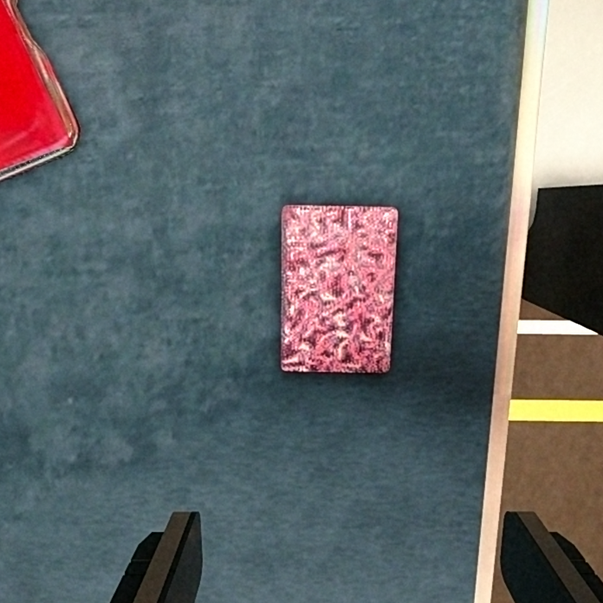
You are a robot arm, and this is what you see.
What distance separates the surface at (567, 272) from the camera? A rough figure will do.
Around 52 cm

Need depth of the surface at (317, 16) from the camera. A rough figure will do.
Around 23 cm

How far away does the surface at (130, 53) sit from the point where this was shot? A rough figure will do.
Around 24 cm

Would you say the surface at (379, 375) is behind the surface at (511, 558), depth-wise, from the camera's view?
Yes

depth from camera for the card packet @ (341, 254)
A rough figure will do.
Around 25 cm

